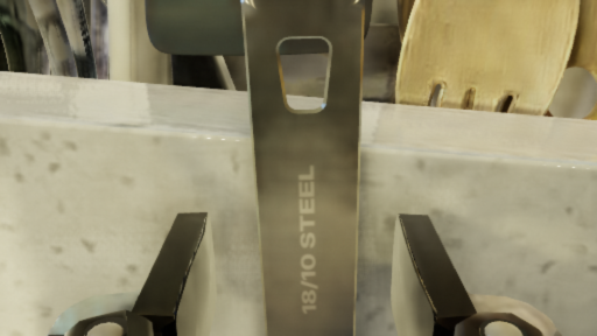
(1) In this image, is the steel ladle at x=301, y=261 over 30 centimetres away from the camera?
Solution: Nope.
(2) Estimate the distance from the camera to the point at x=12, y=317. Roughly is fine. Say it as you would aloud.
Solution: Fourteen centimetres.
(3) Give the depth of the point at x=371, y=65 relative to the camera. Roughly is fine. Say it as you would aloud.
Solution: Twenty-six centimetres.
(4) Distance of the point at x=371, y=65 relative to the steel ladle at x=301, y=261? Roughly is fine. Say it as you would aloud.
Solution: Fifteen centimetres.
(5) How much distance separates the camera from the point at x=34, y=2? Roughly is fine. Say it as you would aloud.
Solution: Twenty-two centimetres.
(6) Which is nearest the camera out of the point at x=39, y=83 and the point at x=303, y=62?
Solution: The point at x=39, y=83.
(7) Camera-to-point at x=50, y=41 range? Roughly is fine. Say it as you would aloud.
Solution: Twenty-three centimetres.
